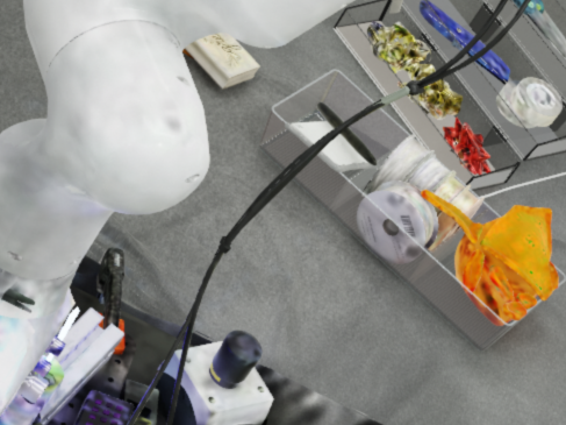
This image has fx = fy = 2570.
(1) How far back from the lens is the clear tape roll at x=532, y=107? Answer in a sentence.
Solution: The clear tape roll at x=532, y=107 is at a depth of 2.78 m.
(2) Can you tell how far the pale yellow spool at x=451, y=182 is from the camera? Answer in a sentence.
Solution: The camera depth at the pale yellow spool at x=451, y=182 is 2.63 m.
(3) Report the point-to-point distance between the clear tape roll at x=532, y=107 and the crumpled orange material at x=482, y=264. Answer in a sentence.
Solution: The crumpled orange material at x=482, y=264 lies at a distance from the clear tape roll at x=532, y=107 of about 0.27 m.
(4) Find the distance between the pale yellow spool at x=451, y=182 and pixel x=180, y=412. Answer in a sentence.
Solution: The direct distance between the pale yellow spool at x=451, y=182 and pixel x=180, y=412 works out to 0.46 m.
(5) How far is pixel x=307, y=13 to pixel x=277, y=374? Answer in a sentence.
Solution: As the crow flies, pixel x=307, y=13 to pixel x=277, y=374 is 0.60 m.
